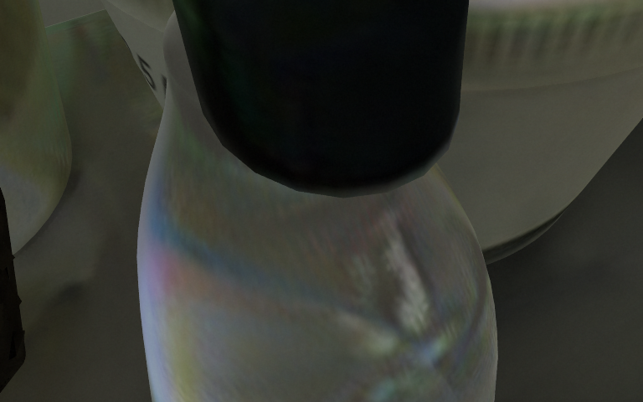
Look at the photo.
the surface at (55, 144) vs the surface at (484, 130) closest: The surface at (484, 130)
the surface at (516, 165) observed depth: 17.0cm
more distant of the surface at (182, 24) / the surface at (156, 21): The surface at (156, 21)
